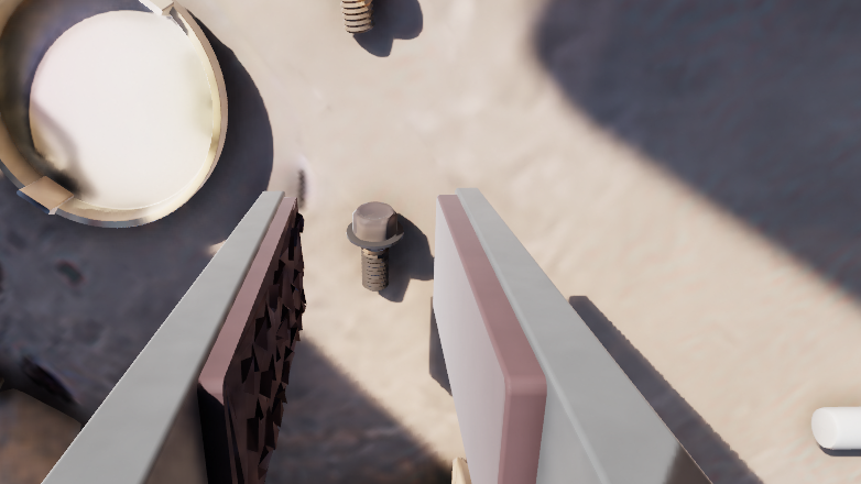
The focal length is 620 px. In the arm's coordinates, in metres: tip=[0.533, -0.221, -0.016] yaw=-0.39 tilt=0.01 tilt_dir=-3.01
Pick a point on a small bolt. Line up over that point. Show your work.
Small bolt: at (369, 234)
Spot straight below the gripper: (371, 205)
Offset right in the picture ≈ 0.000 m
Offset up in the picture ≈ -0.004 m
Picture right, in the arm's axes = (cos(yaw), sin(yaw)) = (cos(-0.39), sin(-0.39)) = (0.925, -0.380)
Picture up, in the arm's axes = (-sin(yaw), cos(yaw)) = (0.380, 0.925)
Move = offset right × picture right + offset up × picture up = 0.000 × (0.925, -0.380) + (-0.004) × (0.380, 0.925) = (-0.002, -0.004) m
New position = tip + move = (0.533, -0.221) + (-0.002, -0.004) = (0.531, -0.225) m
Distance to move = √((-0.002)² + (-0.004)²) = 0.004 m
Lined up before moving (within 0.02 m)? 0.004 < 0.02, so yes
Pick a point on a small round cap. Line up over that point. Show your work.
Small round cap: at (108, 145)
Spot straight below the gripper: (371, 205)
Offset right in the picture ≈ -0.053 m
Offset up in the picture ≈ 0.013 m
Picture right, in the arm's axes = (cos(yaw), sin(yaw)) = (cos(-0.39), sin(-0.39)) = (0.925, -0.380)
Picture up, in the arm's axes = (-sin(yaw), cos(yaw)) = (0.380, 0.925)
Move = offset right × picture right + offset up × picture up = -0.053 × (0.925, -0.380) + 0.013 × (0.380, 0.925) = (-0.044, 0.032) m
New position = tip + move = (0.533, -0.221) + (-0.044, 0.032) = (0.489, -0.189) m
Distance to move = √((-0.044)² + 0.032²) = 0.054 m
Lined up before moving (within 0.02 m)? 0.054 ≥ 0.02, so no
